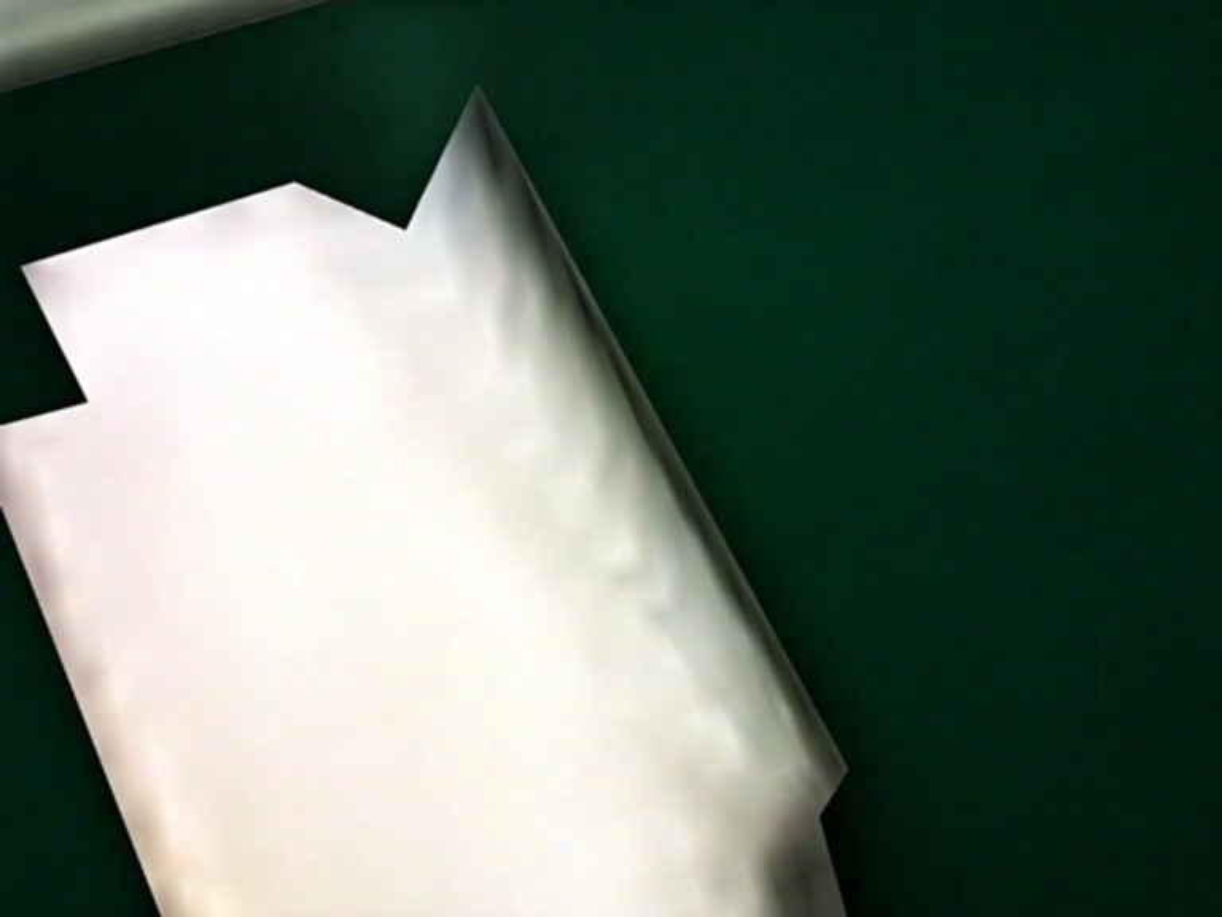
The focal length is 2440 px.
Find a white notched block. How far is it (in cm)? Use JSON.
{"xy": [486, 545], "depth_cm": 42.6}
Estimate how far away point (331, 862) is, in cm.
41.5
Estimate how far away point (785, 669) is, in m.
0.419
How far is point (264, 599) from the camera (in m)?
0.425
